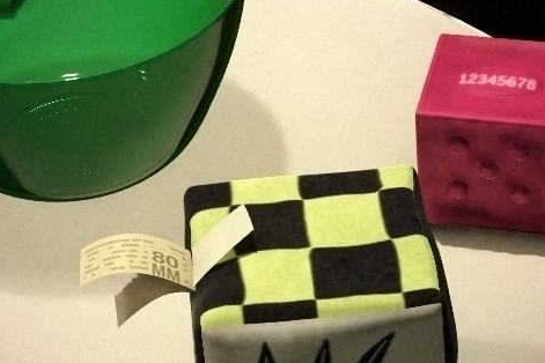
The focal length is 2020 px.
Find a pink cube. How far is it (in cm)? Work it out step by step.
Pixel: (495, 117)
Edge pixels: (487, 228), (503, 38)
Apparent size = √((503 - 487)² + (228 - 38)²) = 191 px
True size ≈ 7.4 cm
Depth = focal length × true size / apparent size = 2020 × 7.4 / 191 = 78.3 cm
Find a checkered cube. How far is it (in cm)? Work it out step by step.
Pixel: (306, 269)
Edge pixels: (114, 301), (444, 270)
Apparent size = √((444 - 114)² + (301 - 270)²) = 331 px
True size ≈ 10.8 cm
Depth = focal length × true size / apparent size = 2020 × 10.8 / 331 = 65.9 cm
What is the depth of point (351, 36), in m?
0.883
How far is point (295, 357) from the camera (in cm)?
62.0
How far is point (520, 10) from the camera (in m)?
2.219
